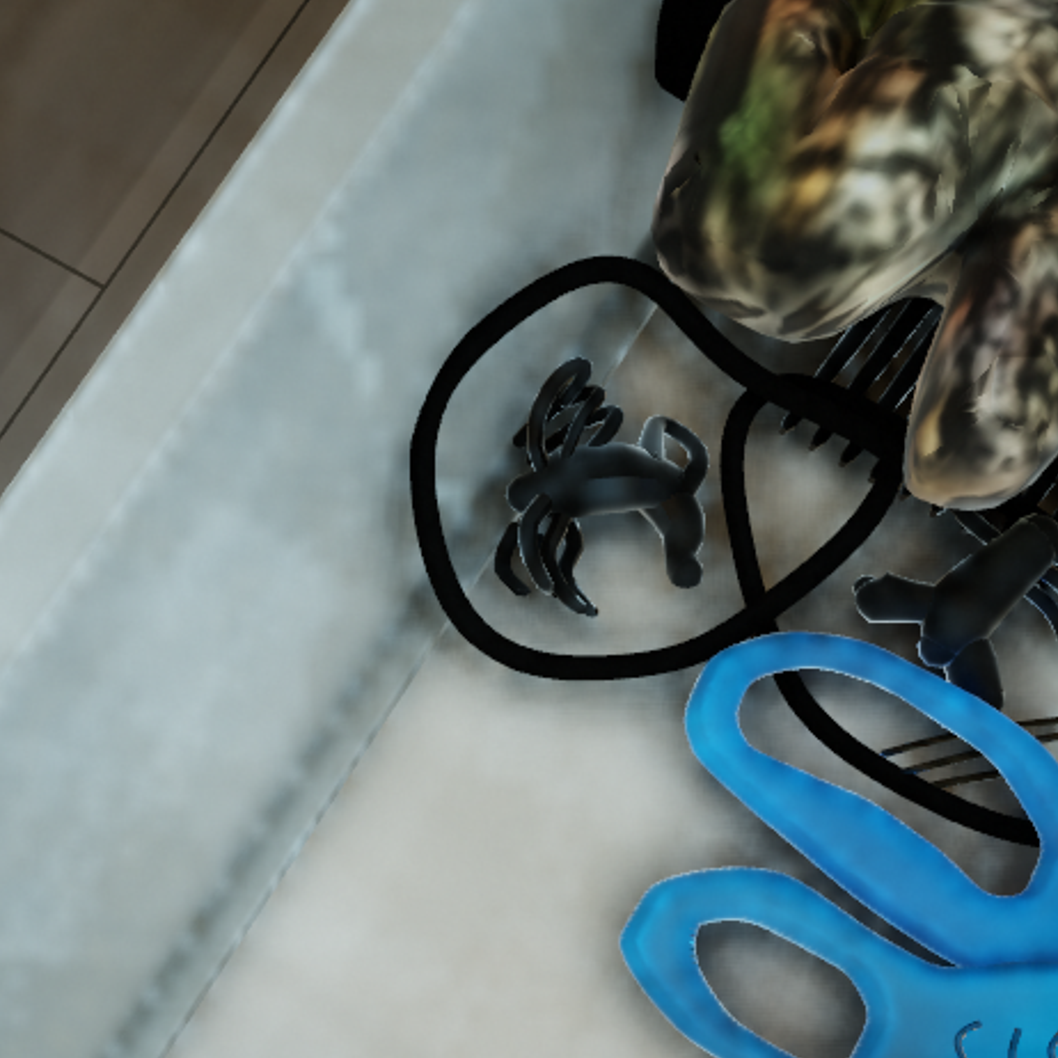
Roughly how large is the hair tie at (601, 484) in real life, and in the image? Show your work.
Real span ≈ 5.9 cm
Edge pixels: (439, 369), (782, 612)
Apparent span = √((782 − 439)² + (612 − 369)²) = 420 px
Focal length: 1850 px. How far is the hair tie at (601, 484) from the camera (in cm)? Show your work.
Depth = focal length × real span ÷ apparent span = 1850 × 5.9 ÷ 420 = 26.0 cm
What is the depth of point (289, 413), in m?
0.232
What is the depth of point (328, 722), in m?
0.271
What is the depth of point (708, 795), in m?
0.264
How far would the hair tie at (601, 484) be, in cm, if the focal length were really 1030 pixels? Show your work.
Depth = focal length × real span ÷ apparent span = 1030 × 5.9 ÷ 420 = 14.5 cm
